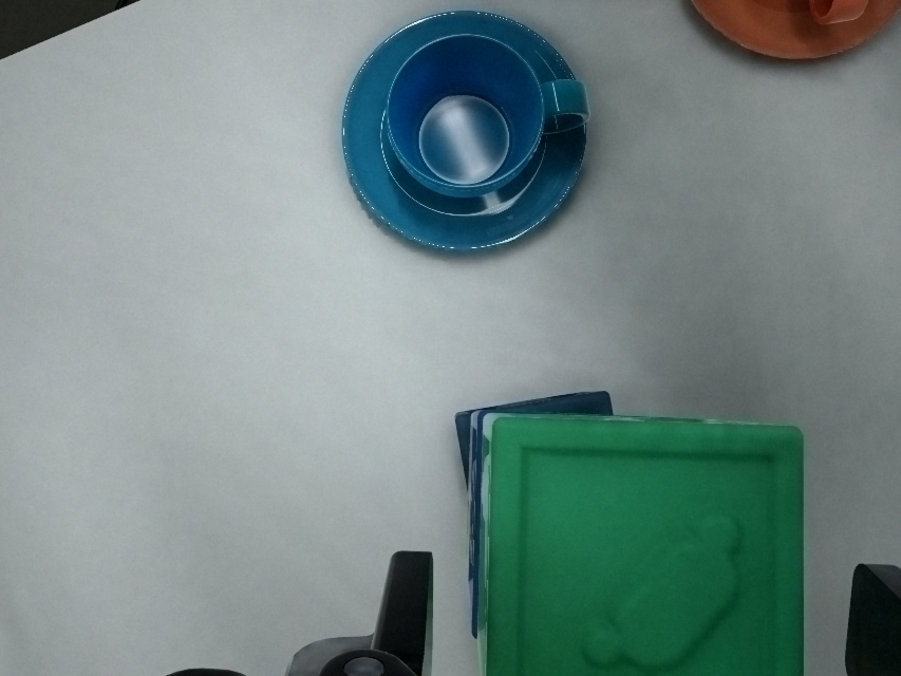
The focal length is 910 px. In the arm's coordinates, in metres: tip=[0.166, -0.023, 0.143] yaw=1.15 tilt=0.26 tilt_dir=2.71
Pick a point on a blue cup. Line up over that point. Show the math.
Blue cup: pixel (456, 125)
Spot straight below the gripper: (592, 547)
Gap right in the image ≈ -0.032 m
Gap up in the image ≈ 0.146 m
Image right, in the arm's axes = (cos(yaw), sin(yaw)) = (cos(1.15), sin(1.15)) = (0.408, 0.913)
Image up, in the arm's axes = (-sin(yaw), cos(yaw)) = (-0.913, 0.408)
Move = gap right × image right + gap up × image up = -0.032 × (0.408, 0.913) + 0.146 × (-0.913, 0.408) = (-0.146, 0.030) m
Target = tip + move = (0.166, -0.023) + (-0.146, 0.030) = (0.020, 0.007) m
Distance to move = √((-0.146)² + 0.030²) = 0.149 m
Already lined up (within 0.02 m)? 0.149 ≥ 0.02, so no
